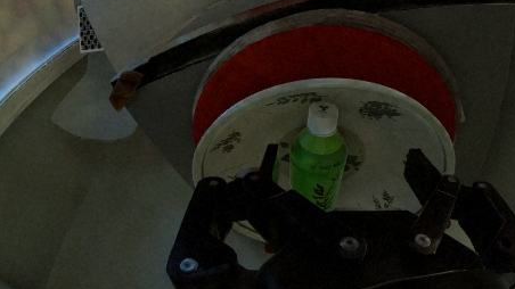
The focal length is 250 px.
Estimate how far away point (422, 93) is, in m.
0.26
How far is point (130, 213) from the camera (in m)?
0.76
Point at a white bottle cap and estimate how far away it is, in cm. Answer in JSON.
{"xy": [325, 121], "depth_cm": 24.0}
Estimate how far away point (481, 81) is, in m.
0.26
